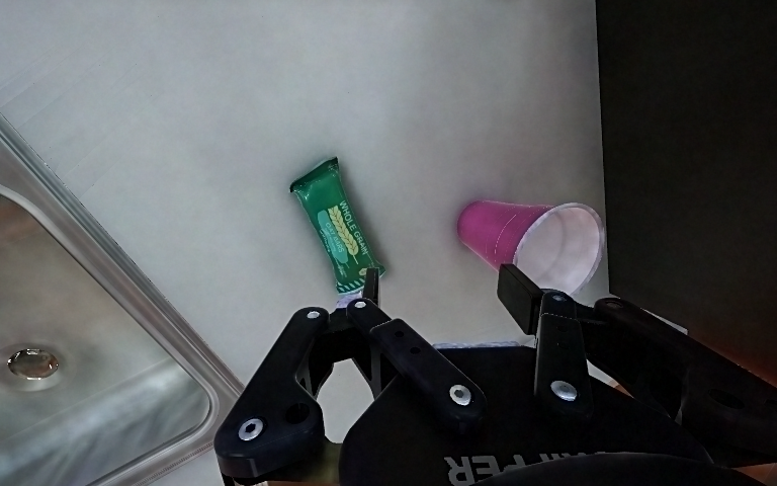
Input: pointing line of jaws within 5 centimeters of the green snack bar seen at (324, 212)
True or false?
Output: false
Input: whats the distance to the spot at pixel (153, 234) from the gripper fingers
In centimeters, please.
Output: 25
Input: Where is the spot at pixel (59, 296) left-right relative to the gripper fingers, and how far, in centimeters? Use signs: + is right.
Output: -41
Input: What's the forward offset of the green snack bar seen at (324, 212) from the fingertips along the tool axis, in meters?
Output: 0.10
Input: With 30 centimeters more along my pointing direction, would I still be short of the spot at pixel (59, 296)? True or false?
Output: false
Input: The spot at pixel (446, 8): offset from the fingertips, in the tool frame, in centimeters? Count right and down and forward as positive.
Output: [+3, -19, +16]
